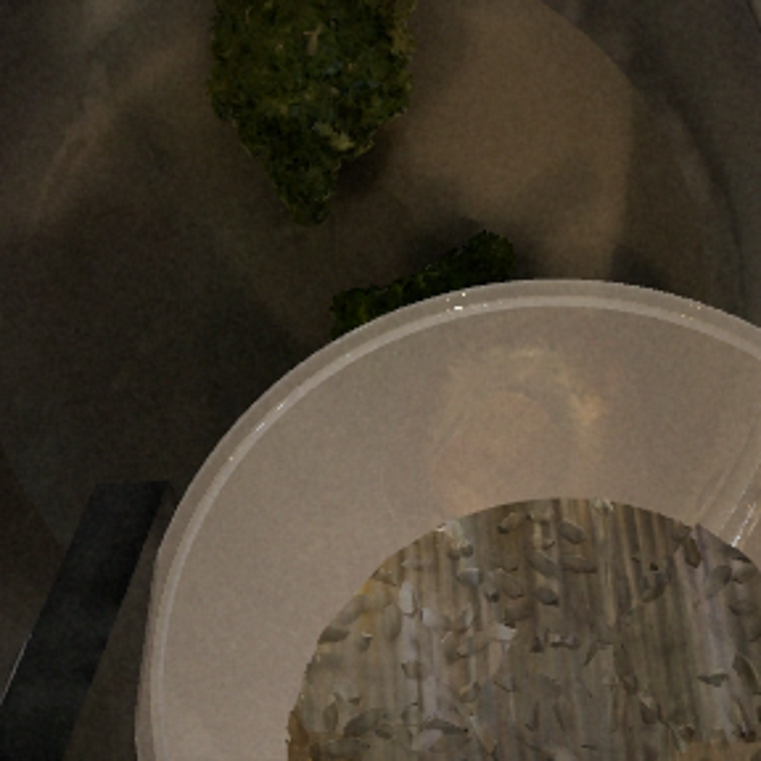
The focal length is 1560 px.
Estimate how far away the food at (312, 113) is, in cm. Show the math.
Real size ≈ 4.3 cm
Edge pixels: (214, 113), (403, 113)
Size in the image = 403 - 214 = 189 px
Depth = focal length * real size / size in the image = 1560 * 4.3 / 189 = 35.5 cm
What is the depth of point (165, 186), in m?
0.39
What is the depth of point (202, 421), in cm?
38.0
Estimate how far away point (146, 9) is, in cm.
38.2
